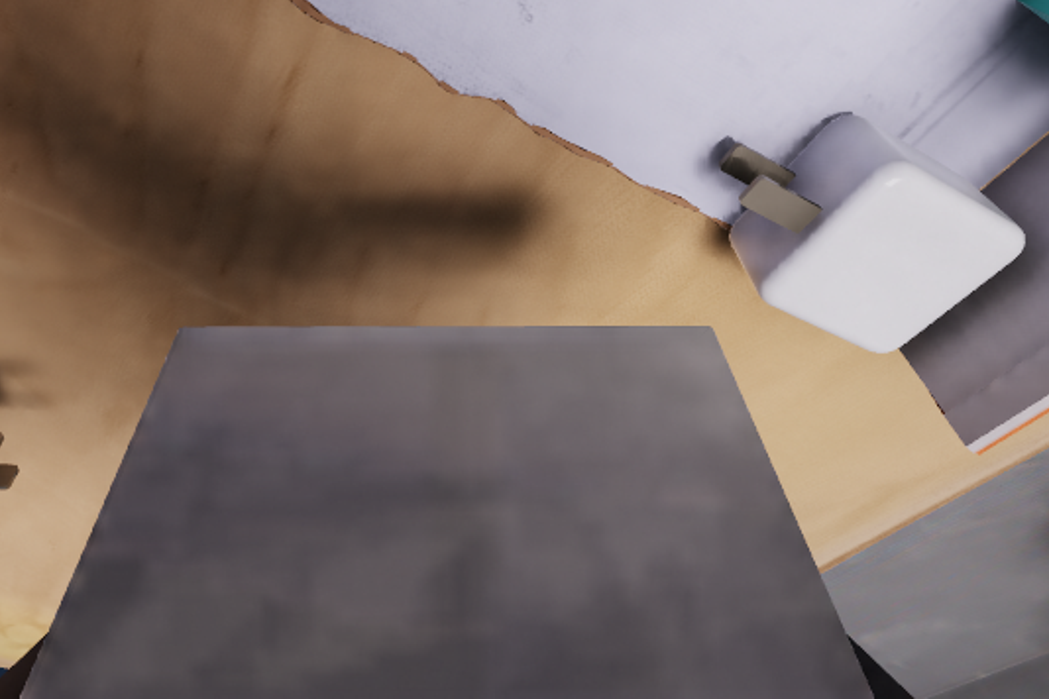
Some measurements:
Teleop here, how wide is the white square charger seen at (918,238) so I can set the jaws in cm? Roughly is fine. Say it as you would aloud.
Four centimetres
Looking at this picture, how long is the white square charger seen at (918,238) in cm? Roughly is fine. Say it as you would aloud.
Five centimetres
